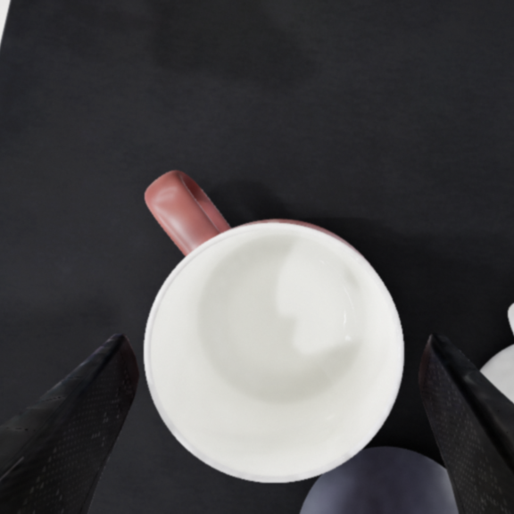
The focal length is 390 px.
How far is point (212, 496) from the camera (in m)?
0.21
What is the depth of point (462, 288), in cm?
20.7
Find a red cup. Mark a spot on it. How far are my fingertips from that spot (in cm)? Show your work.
Where the fingertips would meet: at (278, 354), depth ≈ 13.4 cm
Red cup: at (289, 310), depth ≈ 20.1 cm
Forward = object depth − fingertip depth = 20.1 − 13.4 = 6.7 cm
Right of the fingertips ≈ 0.2 cm
Down from the fingertips ≈ -0.6 cm
Total distance = √(forward² + right² + down²) = √(6.7² + 0.2² + (-0.6)²) = 6.7 cm
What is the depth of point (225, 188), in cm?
20.7
